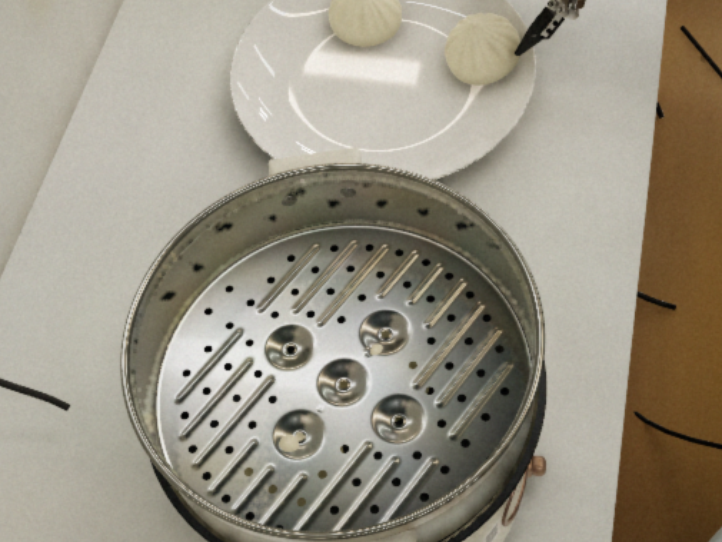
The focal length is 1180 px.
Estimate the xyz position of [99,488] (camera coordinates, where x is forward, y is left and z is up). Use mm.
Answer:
(1012, 223, -185)

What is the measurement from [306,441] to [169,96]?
0.519 m

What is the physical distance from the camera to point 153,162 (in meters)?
1.203

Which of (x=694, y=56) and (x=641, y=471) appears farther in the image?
(x=694, y=56)

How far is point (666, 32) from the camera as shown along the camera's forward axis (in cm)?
223.0

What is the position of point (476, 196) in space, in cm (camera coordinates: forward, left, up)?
(114.6, -11.3, 7.2)

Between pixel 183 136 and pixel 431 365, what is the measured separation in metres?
0.459

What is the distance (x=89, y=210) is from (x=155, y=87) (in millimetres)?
166

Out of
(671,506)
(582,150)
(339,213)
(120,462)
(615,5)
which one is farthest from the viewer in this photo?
(671,506)

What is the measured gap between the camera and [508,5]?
1235 millimetres

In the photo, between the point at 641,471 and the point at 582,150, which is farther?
the point at 641,471

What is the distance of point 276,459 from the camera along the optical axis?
856mm

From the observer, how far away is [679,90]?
2.149 m

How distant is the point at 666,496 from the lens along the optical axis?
1.732 meters

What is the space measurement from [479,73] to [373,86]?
0.112 m

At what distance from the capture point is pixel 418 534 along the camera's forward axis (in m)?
0.776

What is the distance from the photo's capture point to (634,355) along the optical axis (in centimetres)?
186.3
